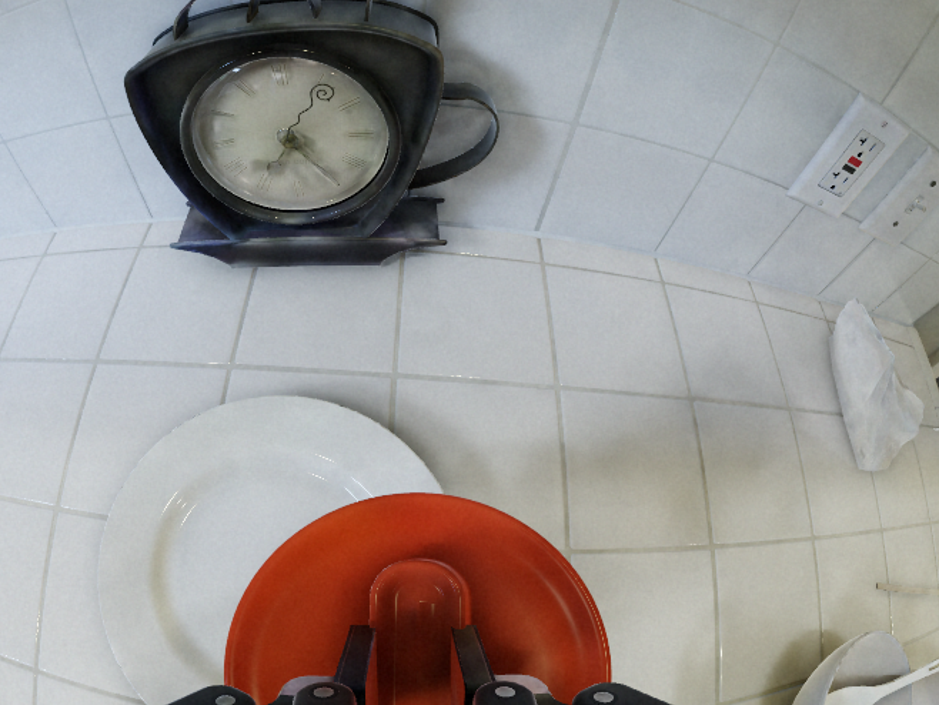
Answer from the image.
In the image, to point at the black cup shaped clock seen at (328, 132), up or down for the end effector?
up

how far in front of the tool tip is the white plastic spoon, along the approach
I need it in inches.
3.7

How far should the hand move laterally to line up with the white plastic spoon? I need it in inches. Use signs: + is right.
12.9

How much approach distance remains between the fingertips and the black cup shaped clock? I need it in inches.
4.7

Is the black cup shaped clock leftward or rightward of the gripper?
left

